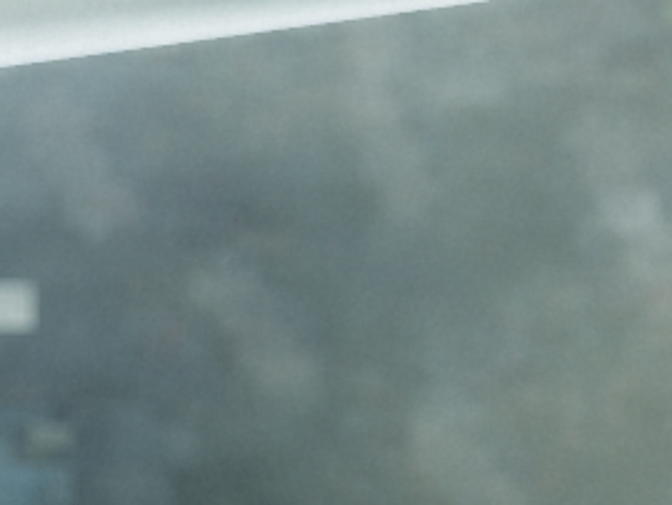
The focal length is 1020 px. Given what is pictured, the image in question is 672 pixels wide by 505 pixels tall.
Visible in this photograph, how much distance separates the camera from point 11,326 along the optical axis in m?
0.082

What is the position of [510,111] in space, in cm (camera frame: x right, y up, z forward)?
(1.6, 1.3, 9.2)

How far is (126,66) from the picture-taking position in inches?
3.18

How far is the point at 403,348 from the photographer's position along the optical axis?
0.307 feet

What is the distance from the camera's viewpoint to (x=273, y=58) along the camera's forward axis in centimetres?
8.4

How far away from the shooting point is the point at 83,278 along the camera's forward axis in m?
0.083

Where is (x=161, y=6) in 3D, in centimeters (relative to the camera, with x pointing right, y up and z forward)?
(-1.3, 1.9, 8.3)

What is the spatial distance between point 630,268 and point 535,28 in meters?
0.027

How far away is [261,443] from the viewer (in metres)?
0.091

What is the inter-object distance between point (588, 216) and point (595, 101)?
1.1 centimetres

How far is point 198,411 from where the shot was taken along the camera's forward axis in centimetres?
8.9

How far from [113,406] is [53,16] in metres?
0.031

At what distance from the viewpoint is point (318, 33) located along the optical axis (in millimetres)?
85

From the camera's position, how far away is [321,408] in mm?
92

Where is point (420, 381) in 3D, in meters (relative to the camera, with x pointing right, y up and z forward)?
(0.008, -0.012, 0.095)
